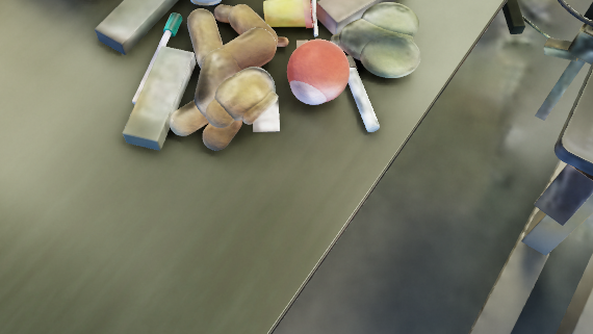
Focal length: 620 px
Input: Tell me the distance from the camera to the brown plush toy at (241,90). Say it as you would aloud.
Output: Six hundred sixty-six millimetres.
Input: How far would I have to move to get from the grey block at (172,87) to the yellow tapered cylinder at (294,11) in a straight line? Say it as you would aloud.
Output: One hundred eighty-one millimetres.
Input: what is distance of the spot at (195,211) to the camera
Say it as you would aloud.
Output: Six hundred seventy-five millimetres.
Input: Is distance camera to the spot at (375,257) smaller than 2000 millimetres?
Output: Yep.
